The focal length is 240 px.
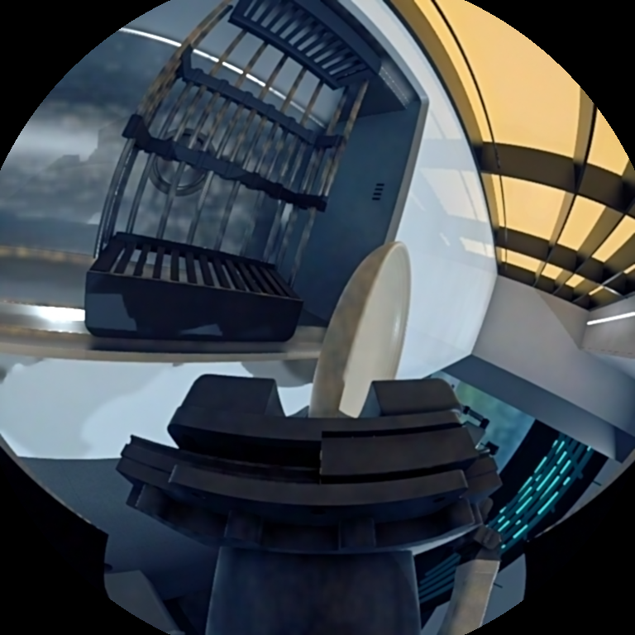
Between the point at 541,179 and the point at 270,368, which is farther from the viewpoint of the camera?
the point at 541,179

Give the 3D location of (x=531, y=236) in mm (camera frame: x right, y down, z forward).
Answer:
(983, -374, 755)

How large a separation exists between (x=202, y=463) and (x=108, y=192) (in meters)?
0.199

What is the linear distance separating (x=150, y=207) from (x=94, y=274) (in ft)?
0.702

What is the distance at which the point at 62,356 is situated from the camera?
0.296ft

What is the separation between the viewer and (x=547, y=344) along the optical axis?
1.046 metres

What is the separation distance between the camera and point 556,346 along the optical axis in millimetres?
1000

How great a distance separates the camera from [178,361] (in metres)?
0.154

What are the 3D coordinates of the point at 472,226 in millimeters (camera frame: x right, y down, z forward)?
(423, -249, 531)

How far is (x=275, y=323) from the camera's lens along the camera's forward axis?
0.810ft

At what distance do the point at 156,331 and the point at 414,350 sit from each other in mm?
464

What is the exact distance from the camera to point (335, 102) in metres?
0.306

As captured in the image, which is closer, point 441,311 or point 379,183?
point 379,183

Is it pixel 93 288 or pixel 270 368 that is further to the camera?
pixel 270 368

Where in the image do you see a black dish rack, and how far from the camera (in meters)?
(269,320), 0.240 meters

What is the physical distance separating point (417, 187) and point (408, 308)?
7.11 inches

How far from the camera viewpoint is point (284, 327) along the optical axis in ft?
0.845

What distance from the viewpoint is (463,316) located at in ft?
2.503
